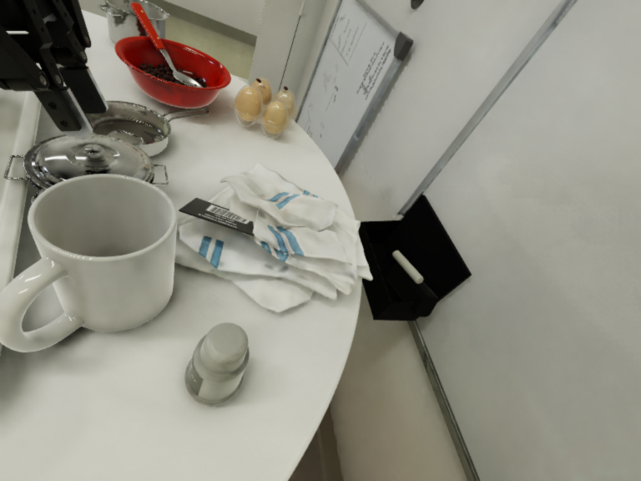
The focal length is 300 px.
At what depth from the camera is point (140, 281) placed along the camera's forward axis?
0.209 metres

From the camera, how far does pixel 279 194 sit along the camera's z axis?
36.6 centimetres

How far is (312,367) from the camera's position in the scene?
0.929ft

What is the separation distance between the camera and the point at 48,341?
20.5cm

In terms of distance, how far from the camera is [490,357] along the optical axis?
17.62 inches

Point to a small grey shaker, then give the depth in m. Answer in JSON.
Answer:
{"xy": [204, 387], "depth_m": 0.212}

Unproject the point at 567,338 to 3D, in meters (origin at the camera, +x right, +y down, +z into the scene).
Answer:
(0.297, 0.118, 0.361)

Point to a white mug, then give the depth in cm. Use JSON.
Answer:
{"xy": [117, 282], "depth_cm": 19.7}

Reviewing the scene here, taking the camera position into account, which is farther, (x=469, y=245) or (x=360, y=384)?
(x=360, y=384)

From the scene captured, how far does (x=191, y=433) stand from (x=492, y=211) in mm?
482

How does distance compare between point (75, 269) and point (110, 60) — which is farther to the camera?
point (110, 60)

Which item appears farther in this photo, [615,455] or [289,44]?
[289,44]

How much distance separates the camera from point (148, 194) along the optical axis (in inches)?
9.31

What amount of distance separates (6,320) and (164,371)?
0.342 feet

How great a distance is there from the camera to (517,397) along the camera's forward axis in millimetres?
405

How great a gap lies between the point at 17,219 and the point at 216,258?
156 millimetres

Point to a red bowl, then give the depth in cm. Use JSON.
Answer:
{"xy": [128, 52], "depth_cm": 46.1}

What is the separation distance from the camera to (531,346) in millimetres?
397

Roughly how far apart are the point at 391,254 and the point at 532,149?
0.327 meters

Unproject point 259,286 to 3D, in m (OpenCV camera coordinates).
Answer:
(-0.063, 0.047, 0.308)
